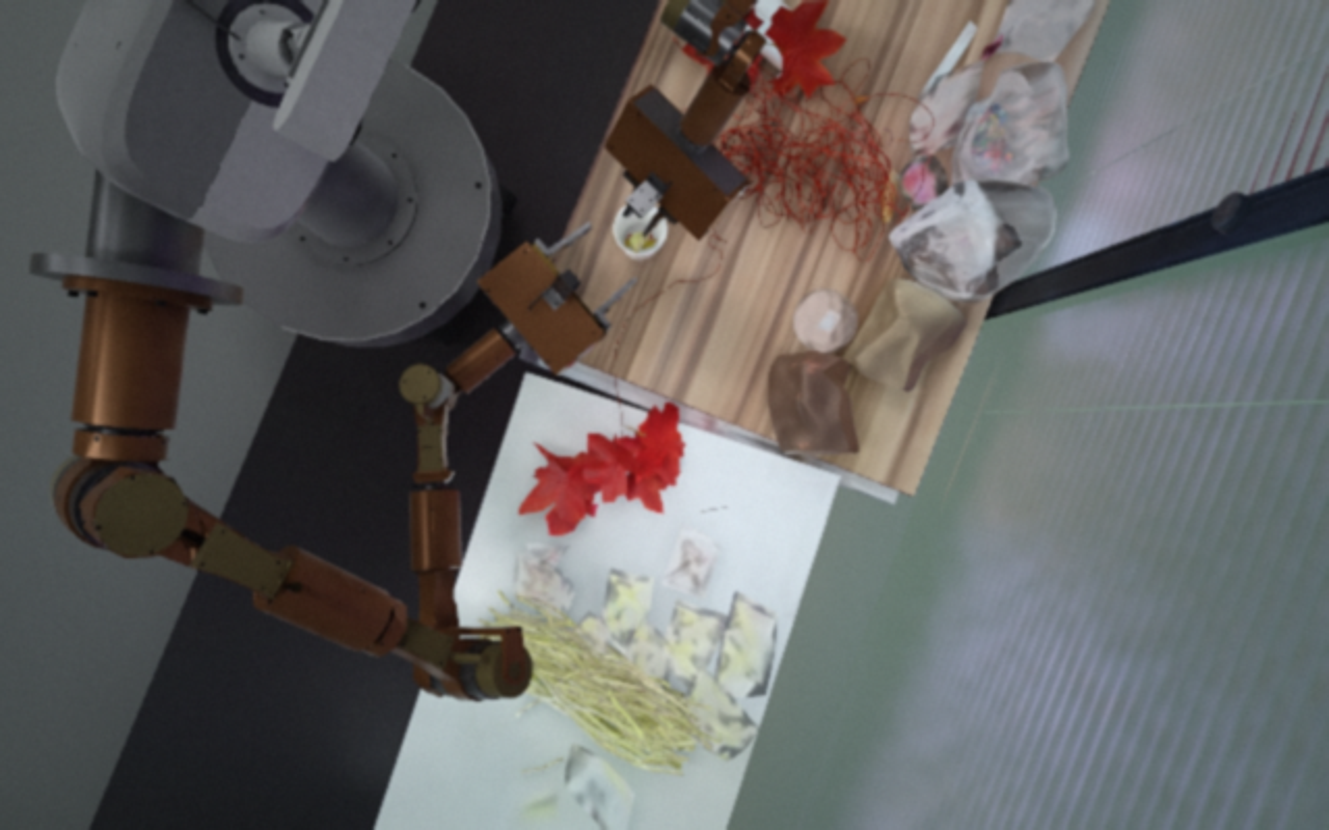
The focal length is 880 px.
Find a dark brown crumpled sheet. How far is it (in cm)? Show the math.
Location: (817, 424)
Edge pixels: (804, 353), (817, 456)
Size in the image = √((817 − 804)² + (456 − 353)²) = 104 px
Actual size ≈ 14.2 cm
Distance from the camera = focal length × actual size / size in the image = 880 × 14.2 / 104 = 120.2 cm
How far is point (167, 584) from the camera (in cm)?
194.4
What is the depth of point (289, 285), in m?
1.623
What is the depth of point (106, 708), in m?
1.938
